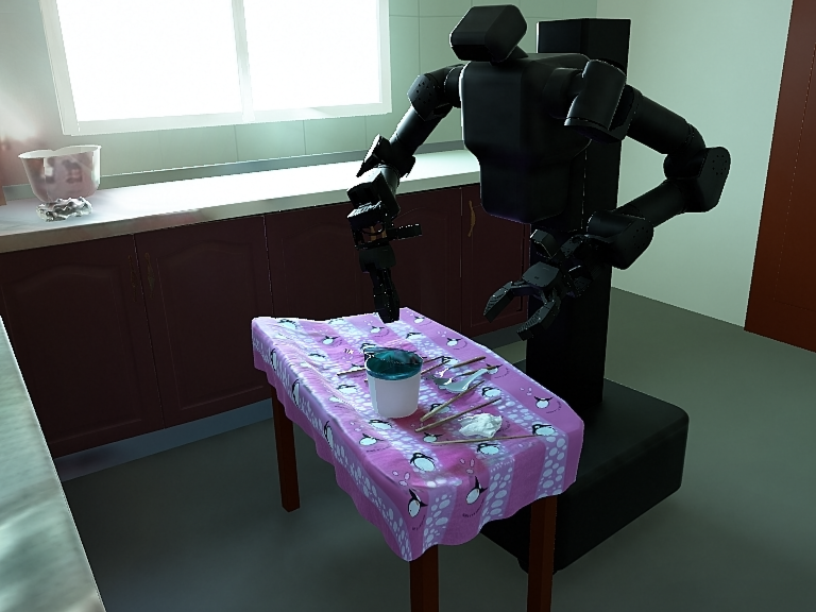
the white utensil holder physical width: 0.11 m
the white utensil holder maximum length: 0.16 m
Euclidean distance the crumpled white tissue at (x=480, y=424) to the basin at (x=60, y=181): 1.67 m
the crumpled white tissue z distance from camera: 1.42 m
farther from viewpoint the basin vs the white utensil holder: the basin
